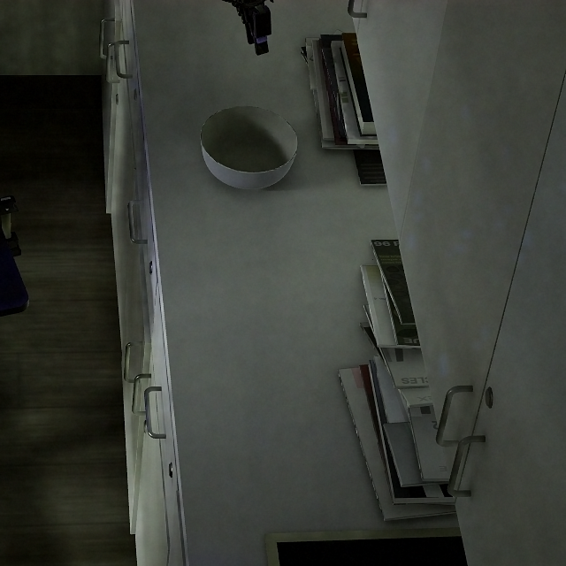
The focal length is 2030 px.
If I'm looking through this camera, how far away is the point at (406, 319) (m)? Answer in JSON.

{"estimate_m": 3.25}

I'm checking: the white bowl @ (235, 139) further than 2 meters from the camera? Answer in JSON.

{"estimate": true}

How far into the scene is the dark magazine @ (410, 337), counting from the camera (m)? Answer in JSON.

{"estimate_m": 3.21}

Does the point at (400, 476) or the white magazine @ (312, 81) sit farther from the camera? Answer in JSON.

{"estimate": "white magazine @ (312, 81)"}

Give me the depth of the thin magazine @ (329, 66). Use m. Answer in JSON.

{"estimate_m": 3.74}

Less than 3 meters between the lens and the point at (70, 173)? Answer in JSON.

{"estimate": false}

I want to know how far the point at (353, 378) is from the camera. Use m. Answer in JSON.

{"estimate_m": 3.25}

